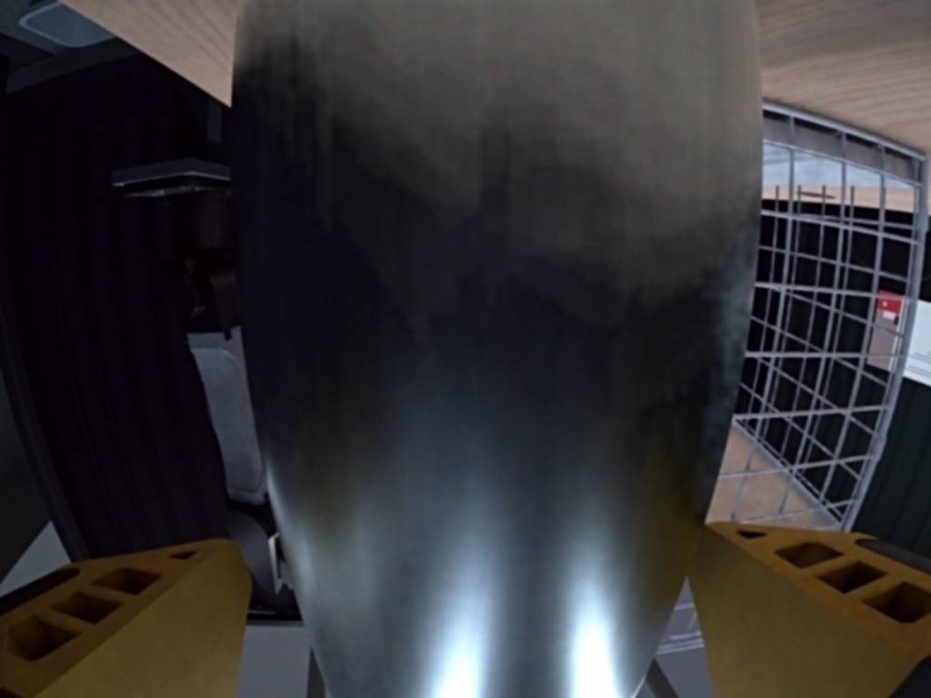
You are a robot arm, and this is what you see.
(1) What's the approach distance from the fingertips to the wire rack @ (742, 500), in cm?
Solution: Approx. 10.8 centimeters.
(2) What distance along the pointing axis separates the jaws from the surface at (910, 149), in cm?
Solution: Approx. 7.1 centimeters.
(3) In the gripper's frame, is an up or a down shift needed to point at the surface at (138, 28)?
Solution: Up.
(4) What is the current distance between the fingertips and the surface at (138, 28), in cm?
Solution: Approx. 13.7 centimeters.
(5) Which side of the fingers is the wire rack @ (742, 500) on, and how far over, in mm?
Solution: Right 155 millimeters.
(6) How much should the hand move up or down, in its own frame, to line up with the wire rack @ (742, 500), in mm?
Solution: Down 86 millimeters.
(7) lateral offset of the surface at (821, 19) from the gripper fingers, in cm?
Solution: Right 7.3 centimeters.
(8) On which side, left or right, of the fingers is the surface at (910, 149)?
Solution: Right.
